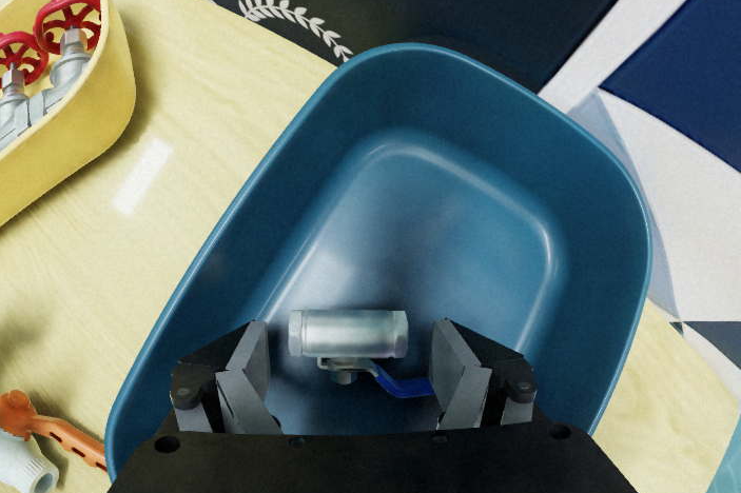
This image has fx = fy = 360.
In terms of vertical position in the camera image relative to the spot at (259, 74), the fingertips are further down.
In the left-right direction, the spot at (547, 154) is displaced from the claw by 3.8 inches right.
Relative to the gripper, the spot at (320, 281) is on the left.
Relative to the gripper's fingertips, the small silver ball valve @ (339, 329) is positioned 0.2 inches left, 0.1 inches up and 0.3 inches forward.
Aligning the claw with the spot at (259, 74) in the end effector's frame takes 2.1 inches left and 5.2 inches up.
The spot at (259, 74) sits 6.6 inches from the gripper's fingertips.
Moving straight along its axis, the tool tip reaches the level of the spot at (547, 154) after 0.8 inches.
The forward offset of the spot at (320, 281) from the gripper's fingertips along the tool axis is 1.5 inches.
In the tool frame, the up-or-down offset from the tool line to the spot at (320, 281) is 0.6 inches up.
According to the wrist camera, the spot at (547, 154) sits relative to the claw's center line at 3.2 inches up.
